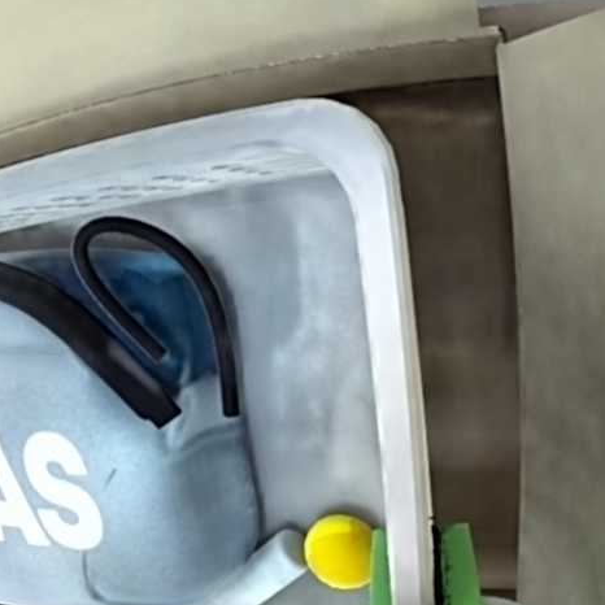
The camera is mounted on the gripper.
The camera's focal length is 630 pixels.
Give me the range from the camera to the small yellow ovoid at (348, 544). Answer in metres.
0.175 m.
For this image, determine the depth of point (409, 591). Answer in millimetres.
104 mm.
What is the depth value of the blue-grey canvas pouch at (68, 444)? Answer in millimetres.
162 mm.
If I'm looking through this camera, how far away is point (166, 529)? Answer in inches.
6.5 in.
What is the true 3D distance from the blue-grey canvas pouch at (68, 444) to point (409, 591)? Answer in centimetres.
10.3 cm.
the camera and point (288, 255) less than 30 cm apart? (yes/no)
Yes.
